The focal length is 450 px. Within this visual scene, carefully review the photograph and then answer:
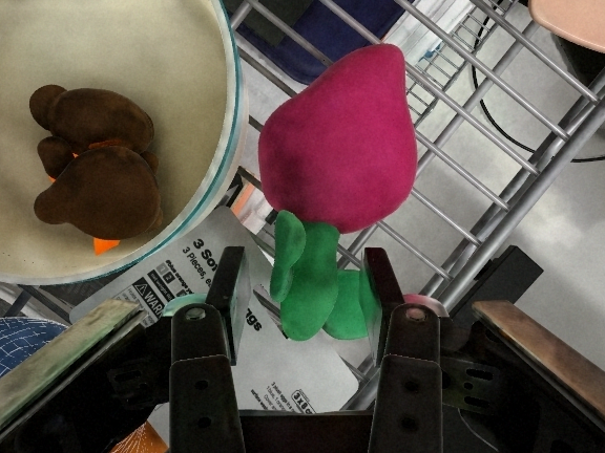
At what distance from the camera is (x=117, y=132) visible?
0.557 ft

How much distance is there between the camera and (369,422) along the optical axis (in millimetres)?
87

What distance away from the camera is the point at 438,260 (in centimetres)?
94.3

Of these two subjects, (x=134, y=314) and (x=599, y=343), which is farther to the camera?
(x=599, y=343)

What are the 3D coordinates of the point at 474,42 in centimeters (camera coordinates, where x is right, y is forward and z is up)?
(34.4, 91.1, 37.0)

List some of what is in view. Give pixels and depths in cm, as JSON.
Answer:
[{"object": "dark brown plush toy", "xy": [91, 190], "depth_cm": 15.9}, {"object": "pink beet toy", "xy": [335, 143], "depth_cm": 15.2}]

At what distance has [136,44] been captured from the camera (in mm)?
191

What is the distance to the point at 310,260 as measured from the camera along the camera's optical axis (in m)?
0.162

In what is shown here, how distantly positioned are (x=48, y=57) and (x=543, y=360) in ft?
0.688

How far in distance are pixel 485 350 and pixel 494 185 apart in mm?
906

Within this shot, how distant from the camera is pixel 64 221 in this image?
0.541 ft

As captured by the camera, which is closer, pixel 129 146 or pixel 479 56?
pixel 129 146

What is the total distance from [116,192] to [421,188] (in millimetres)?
833

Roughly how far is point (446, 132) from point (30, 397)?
179 millimetres

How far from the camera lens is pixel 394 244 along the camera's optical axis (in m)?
0.940

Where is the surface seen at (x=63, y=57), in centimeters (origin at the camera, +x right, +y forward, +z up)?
(-10.1, 19.2, 7.2)

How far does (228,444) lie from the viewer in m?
0.073

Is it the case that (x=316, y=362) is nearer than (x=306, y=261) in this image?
No
